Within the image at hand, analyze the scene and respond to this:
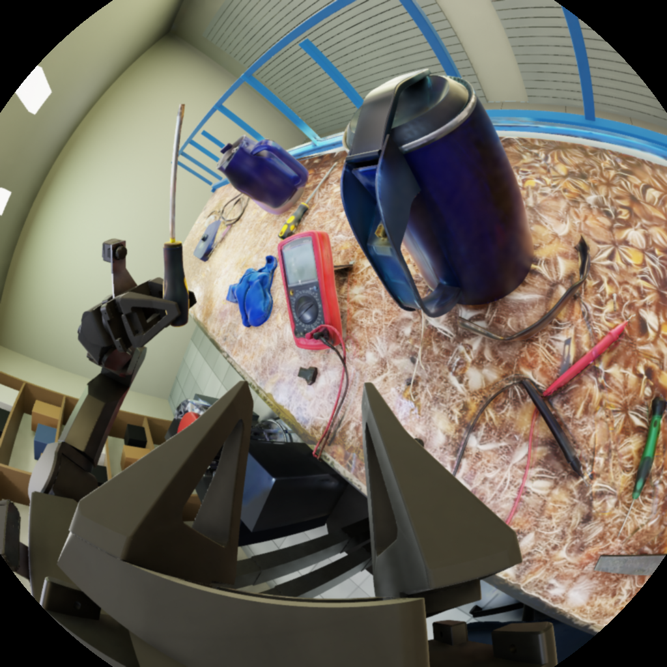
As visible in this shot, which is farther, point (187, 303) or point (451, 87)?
point (187, 303)

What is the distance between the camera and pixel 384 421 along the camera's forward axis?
0.075m

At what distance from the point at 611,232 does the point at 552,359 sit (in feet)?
0.628

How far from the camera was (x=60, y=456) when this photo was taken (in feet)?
0.877

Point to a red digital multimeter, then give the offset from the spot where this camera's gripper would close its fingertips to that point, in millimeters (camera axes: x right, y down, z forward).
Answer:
[304, 307], offset (-31, -61, 292)

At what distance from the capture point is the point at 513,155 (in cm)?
31.3

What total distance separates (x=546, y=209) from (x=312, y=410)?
1.472 feet

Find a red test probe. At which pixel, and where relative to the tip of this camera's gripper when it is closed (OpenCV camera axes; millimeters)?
(618,330), offset (303, -26, 68)

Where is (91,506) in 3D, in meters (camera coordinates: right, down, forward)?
(-0.050, 0.036, 0.033)

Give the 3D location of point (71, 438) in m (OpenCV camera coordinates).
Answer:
(-0.479, 0.191, 0.314)

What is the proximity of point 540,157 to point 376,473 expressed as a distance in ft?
1.600

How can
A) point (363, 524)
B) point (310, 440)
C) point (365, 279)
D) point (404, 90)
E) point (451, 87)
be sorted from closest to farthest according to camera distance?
point (451, 87) → point (404, 90) → point (310, 440) → point (365, 279) → point (363, 524)

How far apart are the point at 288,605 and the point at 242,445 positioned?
0.072 m

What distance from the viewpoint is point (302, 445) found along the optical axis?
1.263 metres

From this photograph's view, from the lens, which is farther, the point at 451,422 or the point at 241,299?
the point at 241,299

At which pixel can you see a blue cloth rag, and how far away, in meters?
(254, 296), 0.561 meters

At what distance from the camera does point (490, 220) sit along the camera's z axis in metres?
0.192

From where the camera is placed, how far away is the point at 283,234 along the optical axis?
0.586 metres

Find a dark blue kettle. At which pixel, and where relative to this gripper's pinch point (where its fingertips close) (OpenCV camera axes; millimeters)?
(471, 236), offset (130, -107, 101)

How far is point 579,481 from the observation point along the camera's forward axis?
16.6 centimetres

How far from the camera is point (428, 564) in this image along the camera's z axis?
0.031 m
